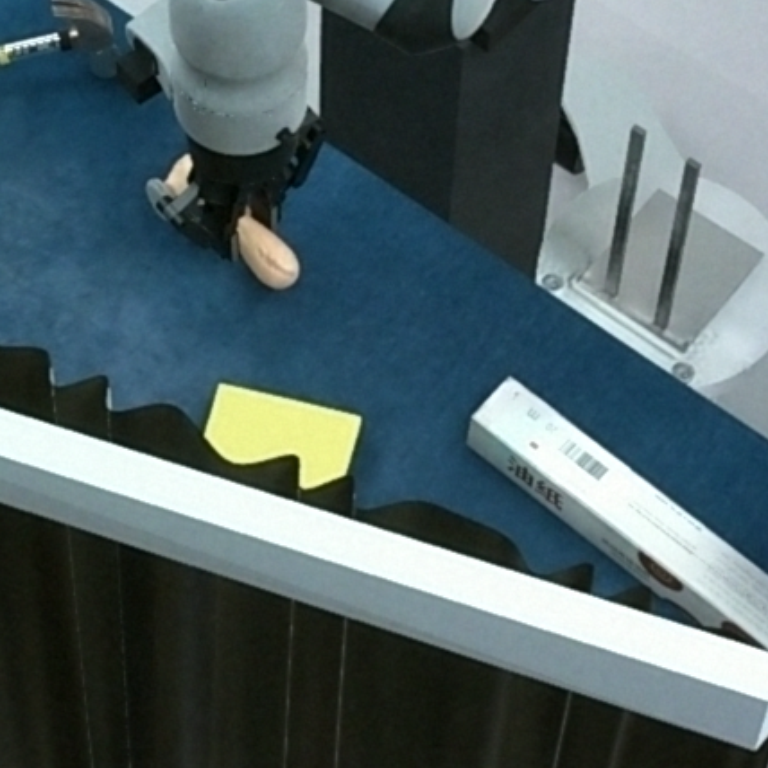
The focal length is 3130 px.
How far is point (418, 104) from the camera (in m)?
2.42
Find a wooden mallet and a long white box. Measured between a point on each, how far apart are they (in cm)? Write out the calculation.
Wooden mallet: pixel (253, 237), depth ≈ 217.1 cm
Long white box: pixel (537, 453), depth ≈ 207.9 cm
Offset in the image plane ≈ 23.2 cm
Depth offset = 217.1 - 207.9 = 9.2 cm
Total distance = sqrt(offset in the image plane^2 + depth offset^2) = sqrt(23.2^2 + 9.2^2) = 25.0 cm
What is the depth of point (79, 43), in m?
2.27
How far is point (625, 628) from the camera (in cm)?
93.0
